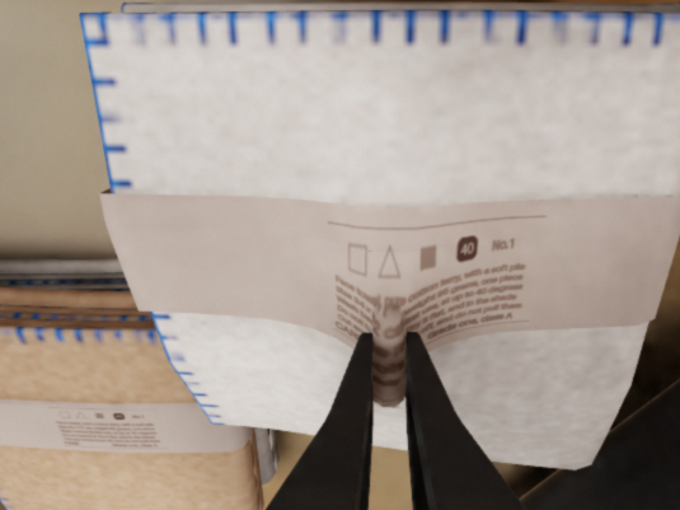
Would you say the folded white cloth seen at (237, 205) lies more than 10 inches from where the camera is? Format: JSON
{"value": false}
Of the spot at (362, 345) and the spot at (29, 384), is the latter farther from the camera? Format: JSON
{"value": true}
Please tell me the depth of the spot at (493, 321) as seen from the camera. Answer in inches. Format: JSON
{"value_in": 5.6}
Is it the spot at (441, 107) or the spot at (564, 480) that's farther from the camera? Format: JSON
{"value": "spot at (564, 480)"}
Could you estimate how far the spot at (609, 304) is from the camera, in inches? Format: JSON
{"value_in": 5.5}
